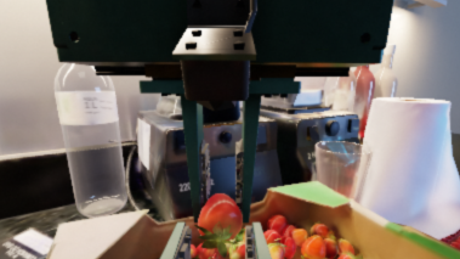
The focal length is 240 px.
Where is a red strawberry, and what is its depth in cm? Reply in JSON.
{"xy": [227, 208], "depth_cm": 13.1}
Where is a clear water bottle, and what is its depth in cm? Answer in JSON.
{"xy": [77, 90], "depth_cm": 33.8}
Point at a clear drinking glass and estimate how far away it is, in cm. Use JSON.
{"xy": [339, 159], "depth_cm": 32.5}
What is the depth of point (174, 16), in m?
0.103
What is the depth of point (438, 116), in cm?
29.6
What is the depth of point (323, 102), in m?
0.496
